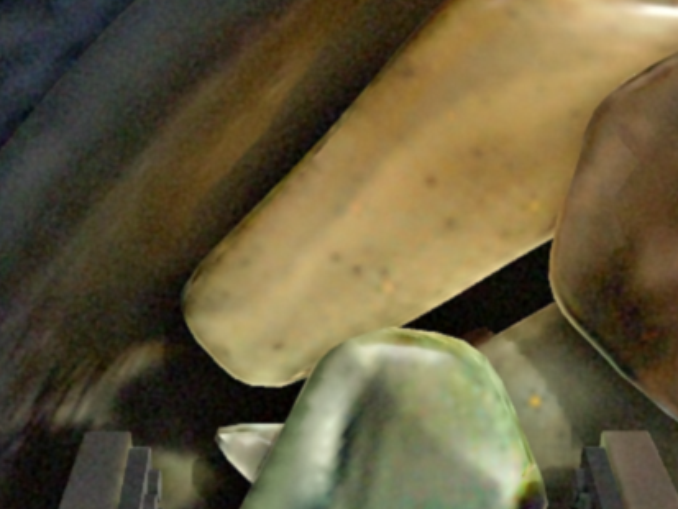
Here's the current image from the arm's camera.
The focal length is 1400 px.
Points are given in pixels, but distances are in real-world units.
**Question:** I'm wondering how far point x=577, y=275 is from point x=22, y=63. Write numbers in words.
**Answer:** six centimetres

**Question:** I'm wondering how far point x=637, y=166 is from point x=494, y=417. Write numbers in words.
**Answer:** three centimetres

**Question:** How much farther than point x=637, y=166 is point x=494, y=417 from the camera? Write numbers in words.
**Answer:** two centimetres

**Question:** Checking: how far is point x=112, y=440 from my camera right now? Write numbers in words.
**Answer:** thirteen centimetres

